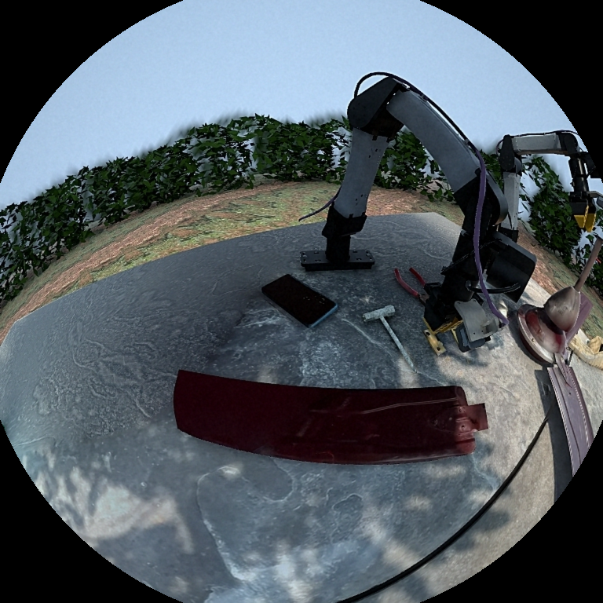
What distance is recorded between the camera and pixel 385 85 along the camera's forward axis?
0.680ft

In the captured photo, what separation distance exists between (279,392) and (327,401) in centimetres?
7.5

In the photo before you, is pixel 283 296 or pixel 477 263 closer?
pixel 477 263

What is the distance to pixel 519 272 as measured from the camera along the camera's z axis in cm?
18.8

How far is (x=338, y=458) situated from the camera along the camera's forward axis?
0.798 ft

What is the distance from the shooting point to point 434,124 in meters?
0.201

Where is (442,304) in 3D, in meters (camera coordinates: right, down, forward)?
(0.217, 0.004, 0.296)

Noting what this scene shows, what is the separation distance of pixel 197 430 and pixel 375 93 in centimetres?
59.0

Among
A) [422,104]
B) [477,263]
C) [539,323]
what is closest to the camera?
[477,263]

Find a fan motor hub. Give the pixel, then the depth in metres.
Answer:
[540,329], 0.293 metres

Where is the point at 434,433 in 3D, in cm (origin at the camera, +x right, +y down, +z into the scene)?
(19.9, 19.8, 25.1)

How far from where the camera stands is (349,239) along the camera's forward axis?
0.533 m

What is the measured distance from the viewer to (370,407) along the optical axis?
298 mm

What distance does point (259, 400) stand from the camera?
314 millimetres

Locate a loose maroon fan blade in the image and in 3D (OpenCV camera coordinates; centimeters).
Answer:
(326, 431), at (3.5, 18.2, 27.5)

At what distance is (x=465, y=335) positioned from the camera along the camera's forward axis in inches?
10.31

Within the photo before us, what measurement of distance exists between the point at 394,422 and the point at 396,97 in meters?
0.491

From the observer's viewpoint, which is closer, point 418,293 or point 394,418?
point 394,418

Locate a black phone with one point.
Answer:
[299,301]

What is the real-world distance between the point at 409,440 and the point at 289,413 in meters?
0.183
